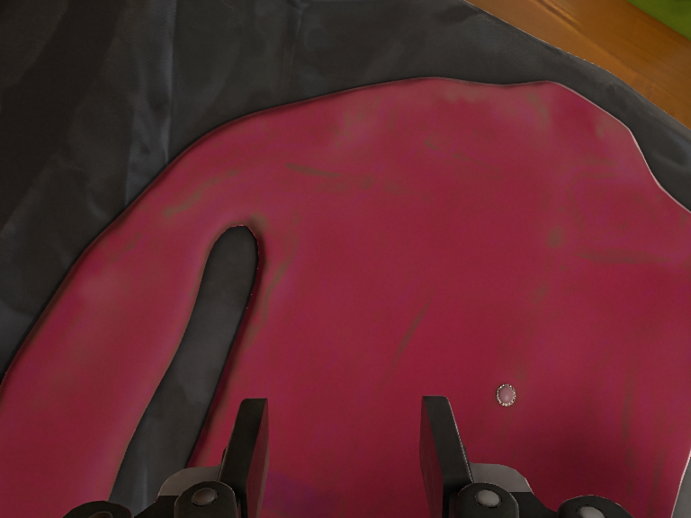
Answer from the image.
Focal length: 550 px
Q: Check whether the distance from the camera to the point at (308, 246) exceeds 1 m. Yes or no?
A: no
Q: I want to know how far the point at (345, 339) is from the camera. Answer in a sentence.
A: In camera coordinates, the point at (345, 339) has a depth of 0.508 m.
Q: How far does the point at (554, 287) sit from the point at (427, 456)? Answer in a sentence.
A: A string stretched from the point at (427, 456) to the point at (554, 287) would measure 0.477 m.
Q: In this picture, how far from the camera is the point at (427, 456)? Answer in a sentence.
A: From the lens, the point at (427, 456) is about 0.140 m away.
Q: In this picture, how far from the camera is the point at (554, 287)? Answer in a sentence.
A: The image puts the point at (554, 287) at a depth of 0.574 m.
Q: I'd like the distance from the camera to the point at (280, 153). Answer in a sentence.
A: The point at (280, 153) sits 0.516 m from the camera.
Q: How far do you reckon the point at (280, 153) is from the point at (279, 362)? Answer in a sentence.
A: A straight line from the point at (280, 153) to the point at (279, 362) would be 0.194 m long.
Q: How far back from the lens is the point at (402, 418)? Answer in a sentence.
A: The camera sees the point at (402, 418) at a depth of 0.511 m.
